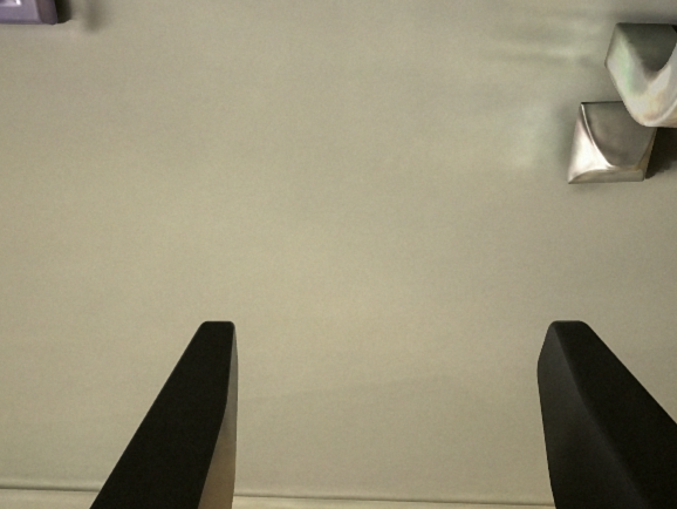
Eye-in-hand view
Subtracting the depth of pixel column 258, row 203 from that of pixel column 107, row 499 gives -3 in.
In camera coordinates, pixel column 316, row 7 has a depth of 5 in.
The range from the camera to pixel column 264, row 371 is 8 in.
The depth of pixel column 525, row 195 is 6 in.
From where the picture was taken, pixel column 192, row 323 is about 7 in away.
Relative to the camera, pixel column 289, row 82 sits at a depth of 6 in.
